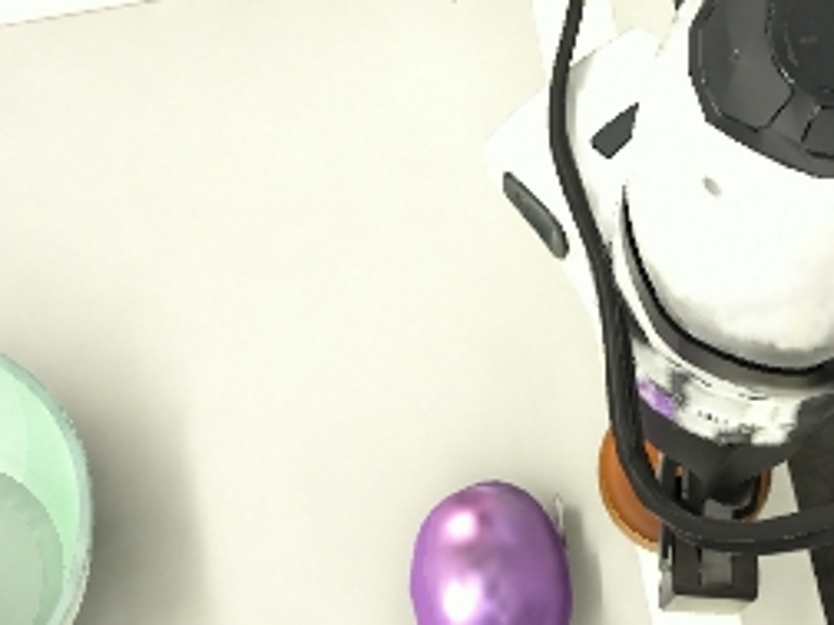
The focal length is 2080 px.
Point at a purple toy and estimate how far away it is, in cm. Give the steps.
Pixel: (471, 540)
Edge pixels: (410, 593), (572, 593)
Apparent size = 572 - 410 = 162 px
Actual size ≈ 6.1 cm
Depth = focal length × actual size / apparent size = 2080 × 6.1 / 162 = 78.3 cm
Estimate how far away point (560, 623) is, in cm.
78.2
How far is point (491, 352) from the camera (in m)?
0.86
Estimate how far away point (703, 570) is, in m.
0.66
